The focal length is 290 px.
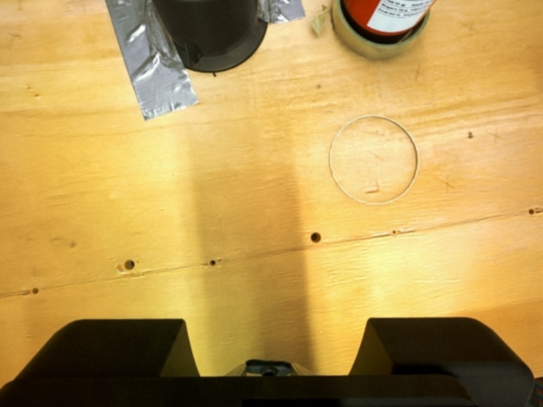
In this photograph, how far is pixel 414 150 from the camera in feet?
0.86

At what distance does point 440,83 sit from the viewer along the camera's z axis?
0.875ft

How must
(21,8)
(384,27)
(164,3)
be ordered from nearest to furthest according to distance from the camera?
1. (164,3)
2. (384,27)
3. (21,8)

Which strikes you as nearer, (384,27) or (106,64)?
(384,27)

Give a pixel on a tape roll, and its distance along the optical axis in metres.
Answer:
(352, 38), 0.248 metres

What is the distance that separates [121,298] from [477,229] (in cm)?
31.4

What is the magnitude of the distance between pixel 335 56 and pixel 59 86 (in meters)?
0.24

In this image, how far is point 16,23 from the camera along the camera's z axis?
253 mm

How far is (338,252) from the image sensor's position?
25.5cm

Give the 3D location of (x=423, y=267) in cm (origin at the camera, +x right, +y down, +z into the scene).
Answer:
(13.3, 5.6, 25.7)

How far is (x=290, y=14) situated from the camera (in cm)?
26.4

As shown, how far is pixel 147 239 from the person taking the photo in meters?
0.25

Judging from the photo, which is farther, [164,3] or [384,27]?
[384,27]

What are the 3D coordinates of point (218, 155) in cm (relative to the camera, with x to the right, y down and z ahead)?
(-4.6, -4.2, 25.5)

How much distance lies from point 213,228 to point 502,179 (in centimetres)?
26.1

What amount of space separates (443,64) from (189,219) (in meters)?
0.27

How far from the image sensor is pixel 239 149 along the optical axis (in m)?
0.26

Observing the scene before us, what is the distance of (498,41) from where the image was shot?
271 millimetres
